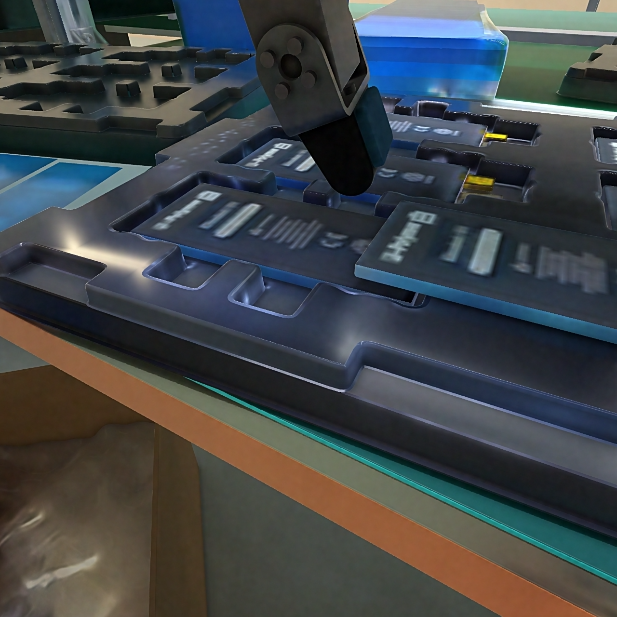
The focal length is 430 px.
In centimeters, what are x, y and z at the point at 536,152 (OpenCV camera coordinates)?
(10.0, -6.9, 19.0)

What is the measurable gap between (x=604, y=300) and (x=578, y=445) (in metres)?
0.037

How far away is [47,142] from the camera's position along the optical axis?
242 mm

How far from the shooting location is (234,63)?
383 mm

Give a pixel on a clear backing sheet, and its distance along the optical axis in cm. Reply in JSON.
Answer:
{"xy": [118, 178], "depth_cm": 21.7}

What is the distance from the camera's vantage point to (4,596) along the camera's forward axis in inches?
22.20

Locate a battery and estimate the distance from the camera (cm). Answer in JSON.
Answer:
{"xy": [543, 291], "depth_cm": 10.5}

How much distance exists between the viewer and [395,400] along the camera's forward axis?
9.5 centimetres

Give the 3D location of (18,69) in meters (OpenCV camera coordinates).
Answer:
(-0.249, -0.205, 0.371)

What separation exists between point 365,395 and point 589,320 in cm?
5.3

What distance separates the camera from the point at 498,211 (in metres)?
0.147

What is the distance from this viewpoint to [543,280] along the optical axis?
10.9cm

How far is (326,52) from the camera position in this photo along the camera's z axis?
0.360 ft

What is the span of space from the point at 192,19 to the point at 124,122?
1.070 ft

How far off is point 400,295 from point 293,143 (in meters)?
0.127

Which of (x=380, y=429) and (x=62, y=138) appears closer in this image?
(x=380, y=429)

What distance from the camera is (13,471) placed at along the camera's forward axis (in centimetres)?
69.7

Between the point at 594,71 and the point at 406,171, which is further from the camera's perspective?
the point at 594,71

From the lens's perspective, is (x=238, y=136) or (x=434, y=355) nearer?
(x=434, y=355)
